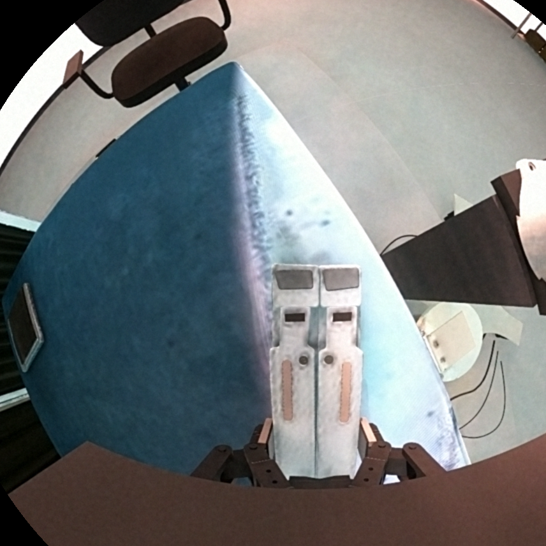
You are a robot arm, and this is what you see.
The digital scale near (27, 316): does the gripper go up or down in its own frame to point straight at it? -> up
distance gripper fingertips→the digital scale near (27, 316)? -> 0.427 m
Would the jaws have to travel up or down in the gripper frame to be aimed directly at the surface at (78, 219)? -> up
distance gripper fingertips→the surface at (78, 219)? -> 0.364 m
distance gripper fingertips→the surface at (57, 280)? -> 0.366 m
